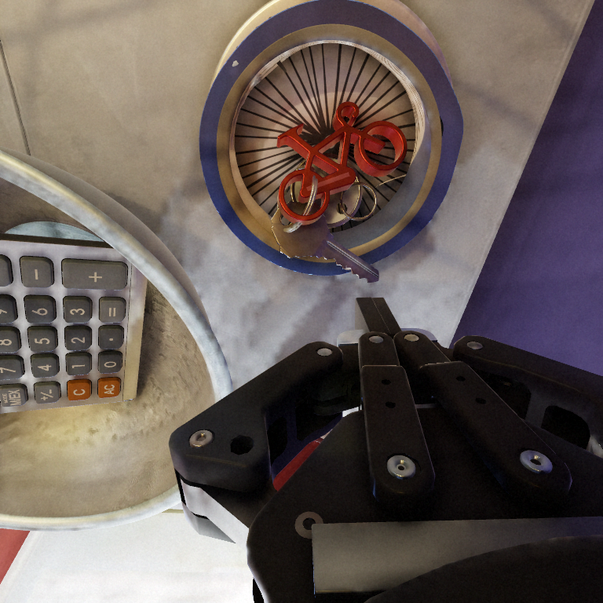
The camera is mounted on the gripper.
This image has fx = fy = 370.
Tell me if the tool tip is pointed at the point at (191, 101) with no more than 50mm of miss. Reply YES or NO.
NO
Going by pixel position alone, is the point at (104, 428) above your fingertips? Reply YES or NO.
NO
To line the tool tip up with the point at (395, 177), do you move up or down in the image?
up
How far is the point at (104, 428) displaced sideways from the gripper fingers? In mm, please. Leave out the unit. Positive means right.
-146
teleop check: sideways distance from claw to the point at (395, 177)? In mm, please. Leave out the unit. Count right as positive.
11
